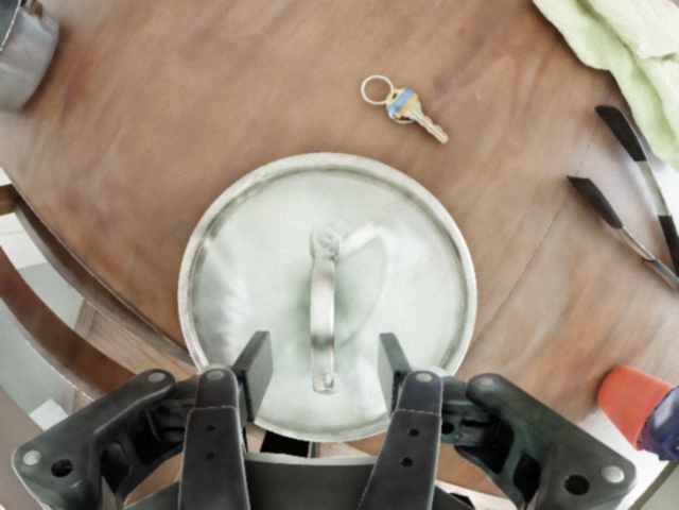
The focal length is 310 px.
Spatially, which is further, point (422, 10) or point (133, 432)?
point (422, 10)

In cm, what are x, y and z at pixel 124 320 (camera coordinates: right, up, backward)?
(-23.1, -7.0, -27.3)

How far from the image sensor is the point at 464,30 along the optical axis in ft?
0.626

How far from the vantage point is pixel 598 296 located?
0.224 m

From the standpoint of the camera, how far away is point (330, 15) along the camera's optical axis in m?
0.190

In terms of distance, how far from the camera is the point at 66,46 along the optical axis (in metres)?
0.184

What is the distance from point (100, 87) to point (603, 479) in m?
0.371

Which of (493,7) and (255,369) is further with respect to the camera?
(493,7)

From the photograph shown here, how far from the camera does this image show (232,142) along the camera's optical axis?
0.205m

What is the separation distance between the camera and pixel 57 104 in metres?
0.195

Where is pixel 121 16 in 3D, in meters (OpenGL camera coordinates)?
(-0.211, 0.231, -0.183)

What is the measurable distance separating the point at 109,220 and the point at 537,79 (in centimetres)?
38.3

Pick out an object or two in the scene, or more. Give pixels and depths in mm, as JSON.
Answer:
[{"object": "small metal key", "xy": [394, 106], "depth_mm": 196}, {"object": "red-orange cup", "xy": [620, 390], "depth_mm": 205}]

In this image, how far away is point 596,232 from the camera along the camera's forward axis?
21.5 cm

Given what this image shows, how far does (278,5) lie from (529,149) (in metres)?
0.231

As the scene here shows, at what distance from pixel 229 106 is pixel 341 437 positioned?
9.84 inches

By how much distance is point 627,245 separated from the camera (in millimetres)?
217

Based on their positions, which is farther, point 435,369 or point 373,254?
point 373,254
